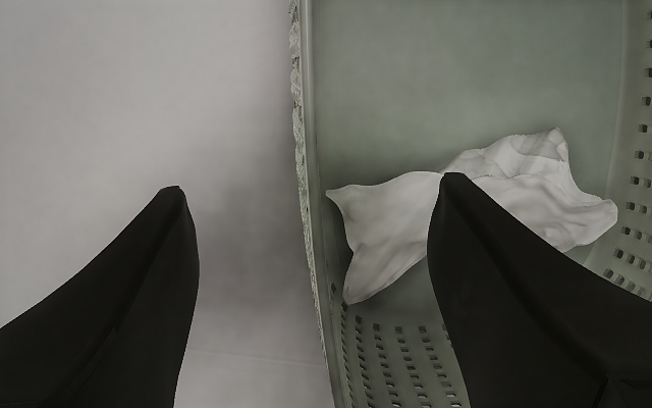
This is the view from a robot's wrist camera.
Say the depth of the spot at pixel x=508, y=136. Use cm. ~22.4 centimeters
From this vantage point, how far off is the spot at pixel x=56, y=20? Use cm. ~19.4 centimeters
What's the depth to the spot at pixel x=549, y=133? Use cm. ~22.4 centimeters
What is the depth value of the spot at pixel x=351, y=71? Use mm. ~209 millimeters
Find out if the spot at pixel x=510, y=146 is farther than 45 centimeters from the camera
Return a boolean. False
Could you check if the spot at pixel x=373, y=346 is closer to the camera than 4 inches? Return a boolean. False
